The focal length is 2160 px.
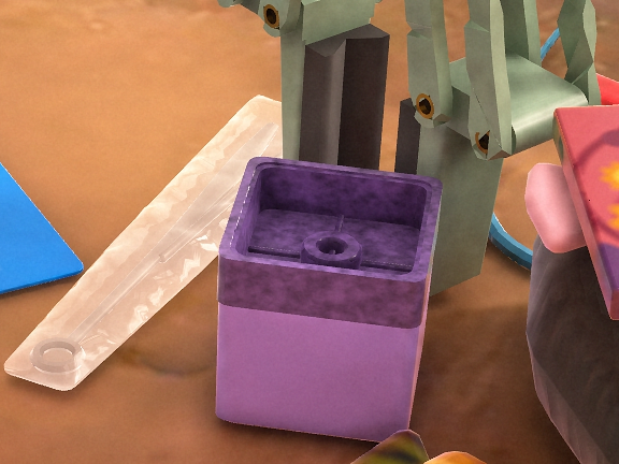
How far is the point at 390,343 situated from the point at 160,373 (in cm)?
6.4

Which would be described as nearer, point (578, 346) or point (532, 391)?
point (578, 346)

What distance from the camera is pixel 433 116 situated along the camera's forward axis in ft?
1.61

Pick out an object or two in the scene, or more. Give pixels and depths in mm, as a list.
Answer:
- purple square container (292,235): 496 mm
- translucent flat strip (180,250): 538 mm

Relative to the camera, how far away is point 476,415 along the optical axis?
1.638 feet

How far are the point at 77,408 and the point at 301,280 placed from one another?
65 millimetres

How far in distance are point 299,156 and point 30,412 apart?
0.335 ft

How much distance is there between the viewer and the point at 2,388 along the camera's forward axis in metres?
0.50

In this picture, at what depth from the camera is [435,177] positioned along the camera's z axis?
19.91 inches

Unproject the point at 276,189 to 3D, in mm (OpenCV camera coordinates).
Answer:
(-8, -10, 503)

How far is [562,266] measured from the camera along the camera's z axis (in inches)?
18.57

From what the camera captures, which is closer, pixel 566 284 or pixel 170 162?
pixel 566 284

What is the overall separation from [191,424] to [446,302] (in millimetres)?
82

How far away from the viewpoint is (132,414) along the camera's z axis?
492 millimetres

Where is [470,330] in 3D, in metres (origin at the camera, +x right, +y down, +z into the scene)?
(0.039, 0.024, 0.529)

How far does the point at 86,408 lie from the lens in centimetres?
49.3

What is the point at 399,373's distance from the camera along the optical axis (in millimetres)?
475

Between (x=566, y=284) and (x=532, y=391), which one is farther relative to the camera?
(x=532, y=391)
